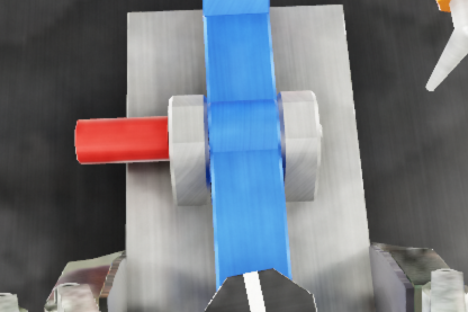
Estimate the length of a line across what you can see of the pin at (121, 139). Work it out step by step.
Physical size ≈ 1.1 cm
Edges: (121, 118), (123, 162)
Size in pixels = sqrt((123 - 121)^2 + (162 - 118)^2) = 44 px
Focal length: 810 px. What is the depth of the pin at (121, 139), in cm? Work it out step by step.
Distance = focal length * physical size / size in pixels = 810 * 1.1 / 44 = 20.3 cm
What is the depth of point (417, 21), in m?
0.273
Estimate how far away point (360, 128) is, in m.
0.258
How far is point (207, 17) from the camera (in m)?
0.219
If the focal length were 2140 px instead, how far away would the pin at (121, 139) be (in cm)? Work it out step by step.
Distance = focal length * physical size / size in pixels = 2140 * 1.1 / 44 = 53.5 cm
